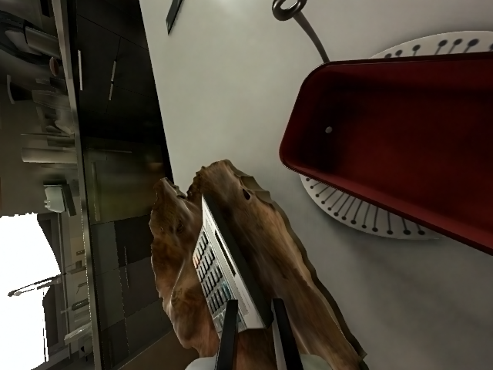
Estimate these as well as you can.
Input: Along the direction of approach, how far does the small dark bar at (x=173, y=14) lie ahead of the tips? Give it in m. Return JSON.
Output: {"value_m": 0.195}
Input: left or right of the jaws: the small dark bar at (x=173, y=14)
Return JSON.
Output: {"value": "left"}
